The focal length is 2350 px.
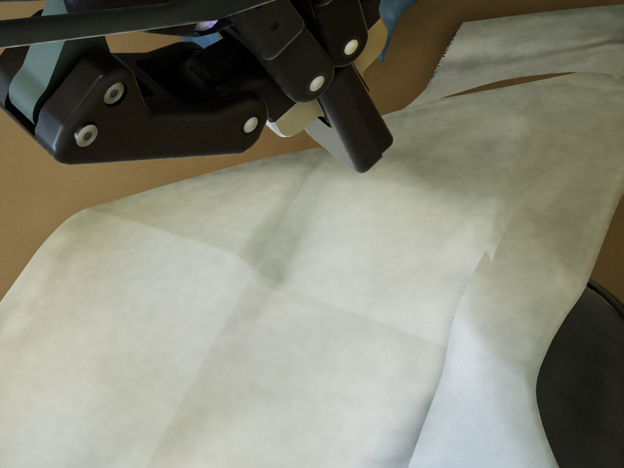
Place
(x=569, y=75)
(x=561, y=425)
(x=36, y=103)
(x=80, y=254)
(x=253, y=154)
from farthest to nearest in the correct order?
(x=253, y=154) → (x=569, y=75) → (x=80, y=254) → (x=561, y=425) → (x=36, y=103)

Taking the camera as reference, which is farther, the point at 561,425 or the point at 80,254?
the point at 80,254

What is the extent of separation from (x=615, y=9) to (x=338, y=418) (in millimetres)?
268

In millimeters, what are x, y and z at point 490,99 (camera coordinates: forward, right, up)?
(766, 58, 44)

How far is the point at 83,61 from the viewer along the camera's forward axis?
47.7cm

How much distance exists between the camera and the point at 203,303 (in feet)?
2.28

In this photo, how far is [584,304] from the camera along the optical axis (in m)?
0.75

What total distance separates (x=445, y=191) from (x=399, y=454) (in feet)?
0.28

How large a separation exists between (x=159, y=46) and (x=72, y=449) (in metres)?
0.24

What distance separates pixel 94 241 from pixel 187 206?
32mm

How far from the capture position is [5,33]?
0.38 meters

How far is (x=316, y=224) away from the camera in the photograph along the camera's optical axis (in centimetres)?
70.9

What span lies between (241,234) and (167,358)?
47 millimetres

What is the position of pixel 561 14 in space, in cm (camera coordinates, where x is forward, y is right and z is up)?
(87.8, 9.3, 8.2)

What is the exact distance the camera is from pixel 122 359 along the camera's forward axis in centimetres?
69.2

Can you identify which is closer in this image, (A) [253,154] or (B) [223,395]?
(B) [223,395]

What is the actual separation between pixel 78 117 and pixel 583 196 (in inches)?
10.20

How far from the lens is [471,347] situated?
655 mm

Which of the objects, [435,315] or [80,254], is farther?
[80,254]

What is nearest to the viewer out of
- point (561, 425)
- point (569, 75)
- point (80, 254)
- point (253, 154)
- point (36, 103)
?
point (36, 103)

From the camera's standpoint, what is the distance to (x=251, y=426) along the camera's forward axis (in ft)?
2.20

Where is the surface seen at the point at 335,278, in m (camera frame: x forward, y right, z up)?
(0.692, 0.007, -0.013)

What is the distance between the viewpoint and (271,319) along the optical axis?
68.9 centimetres
